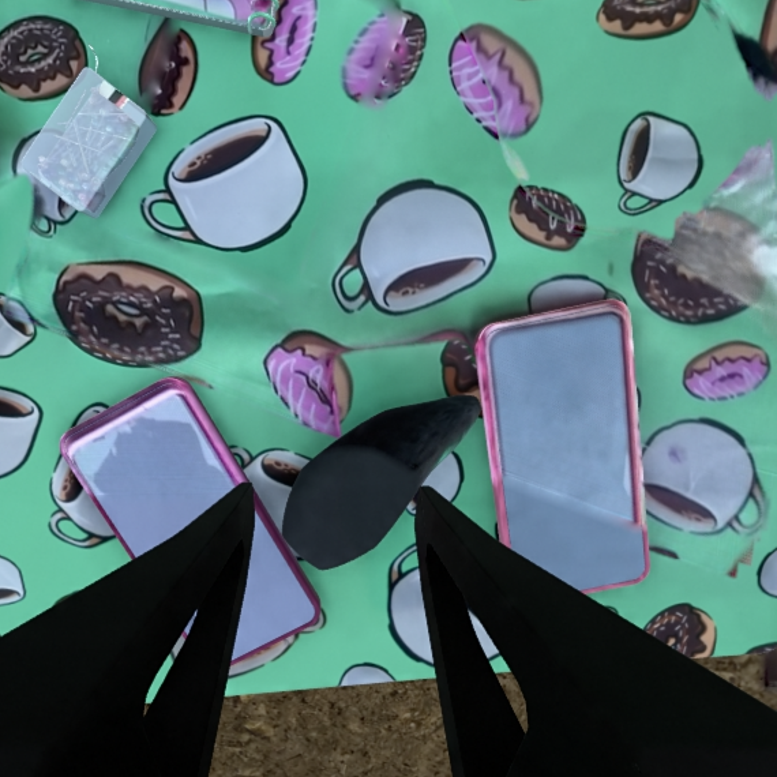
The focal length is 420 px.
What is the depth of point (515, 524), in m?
0.241
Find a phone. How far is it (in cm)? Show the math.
Location: (586, 492)
Edge pixels: (489, 460), (640, 441)
Apparent span = √((640 - 489)² + (460 - 441)²) = 152 px
True span ≈ 8.4 cm
Distance = focal length × true span / apparent span = 420 × 8.4 / 152 = 23.2 cm
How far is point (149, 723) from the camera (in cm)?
8.0
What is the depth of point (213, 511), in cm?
8.8
